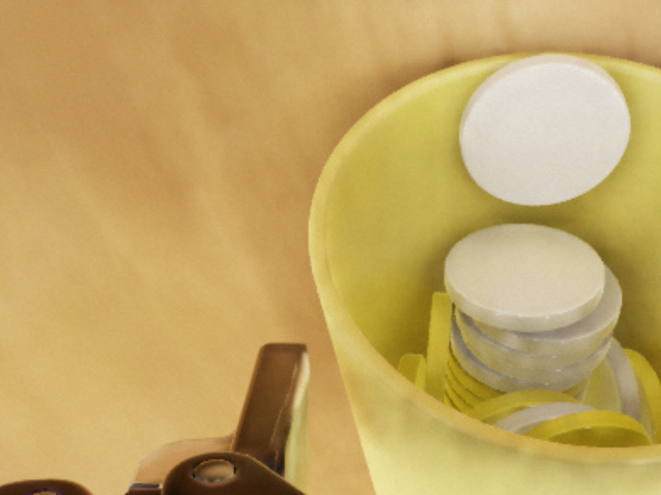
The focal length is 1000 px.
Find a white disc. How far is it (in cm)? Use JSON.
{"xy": [556, 131], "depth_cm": 16.8}
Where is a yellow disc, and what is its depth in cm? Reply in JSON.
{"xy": [439, 319], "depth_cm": 18.0}
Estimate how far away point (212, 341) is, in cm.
21.8
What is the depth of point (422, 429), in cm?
13.2
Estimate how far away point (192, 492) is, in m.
0.109
